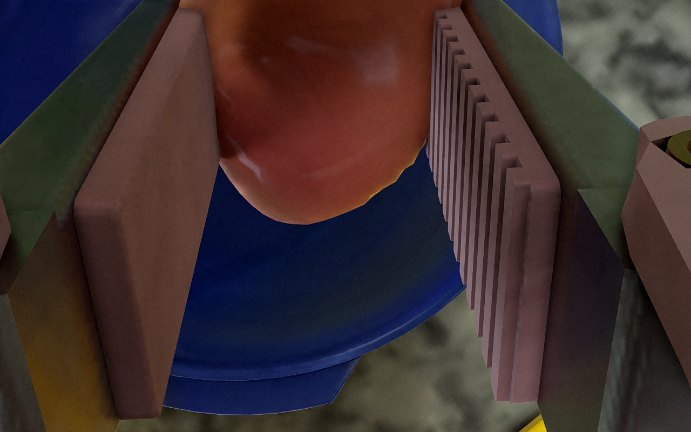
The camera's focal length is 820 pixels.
Give the depth of the spot at (627, 208) relative to the camera. (Unit: centimetres) Tell me briefly. In this image, the depth of the spot at (627, 208) is roughly 4.5cm.
distance camera the spot at (112, 5)
(Unit: centimetres) Tell me briefly. The range from the camera to the spot at (112, 5) is 18.8cm.
Report the point-to-point distance between the spot at (525, 2) and the spot at (337, 160). (Unit: centimetres) Tell me briefly. Going straight from the spot at (525, 2) to the spot at (337, 160) covers 6.4cm.
